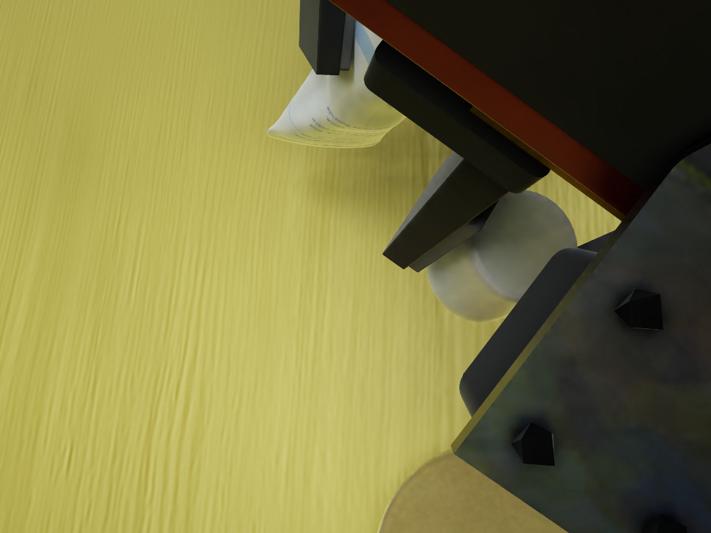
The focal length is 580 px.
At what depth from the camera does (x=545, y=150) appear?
6.5 cm

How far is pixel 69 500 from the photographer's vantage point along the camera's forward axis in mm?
283

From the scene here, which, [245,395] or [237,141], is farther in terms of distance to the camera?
[237,141]

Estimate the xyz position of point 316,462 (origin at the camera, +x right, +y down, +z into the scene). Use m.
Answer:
(-0.018, 0.089, 0.260)

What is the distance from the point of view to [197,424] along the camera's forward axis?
0.912 ft

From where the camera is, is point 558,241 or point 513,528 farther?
point 513,528

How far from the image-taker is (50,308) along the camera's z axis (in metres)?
0.32

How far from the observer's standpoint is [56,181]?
0.34m

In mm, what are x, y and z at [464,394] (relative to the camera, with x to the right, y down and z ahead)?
(13, 15, 69)

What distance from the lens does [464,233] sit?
110 mm

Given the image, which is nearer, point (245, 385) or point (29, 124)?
point (245, 385)

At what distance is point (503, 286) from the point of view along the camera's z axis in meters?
0.12

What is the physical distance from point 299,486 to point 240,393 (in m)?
0.05

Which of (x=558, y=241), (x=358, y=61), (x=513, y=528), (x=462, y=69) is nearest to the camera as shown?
(x=462, y=69)

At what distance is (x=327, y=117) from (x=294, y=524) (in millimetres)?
176

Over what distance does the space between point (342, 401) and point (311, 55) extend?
0.16 meters

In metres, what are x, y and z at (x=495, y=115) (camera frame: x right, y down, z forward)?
(0.016, -0.017, 0.064)

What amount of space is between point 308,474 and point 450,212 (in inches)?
7.50

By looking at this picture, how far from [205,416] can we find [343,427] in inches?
2.74

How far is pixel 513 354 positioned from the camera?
0.205ft

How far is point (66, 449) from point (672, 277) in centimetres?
30.9

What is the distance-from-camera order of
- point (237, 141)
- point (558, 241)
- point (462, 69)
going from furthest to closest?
point (237, 141)
point (558, 241)
point (462, 69)

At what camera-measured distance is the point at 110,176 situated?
331 mm
